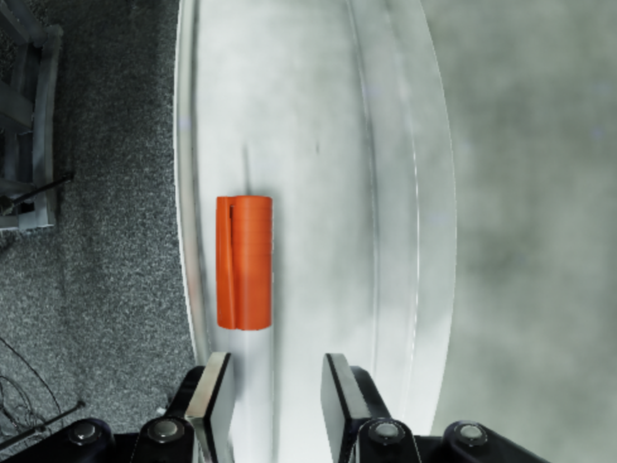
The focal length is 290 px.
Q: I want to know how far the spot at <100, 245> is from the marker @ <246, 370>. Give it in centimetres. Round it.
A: 73
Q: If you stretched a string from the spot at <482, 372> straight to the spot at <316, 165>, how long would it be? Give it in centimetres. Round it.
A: 44
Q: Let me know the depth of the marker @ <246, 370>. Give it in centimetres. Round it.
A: 9
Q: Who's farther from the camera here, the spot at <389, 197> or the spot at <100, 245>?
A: spot at <100, 245>
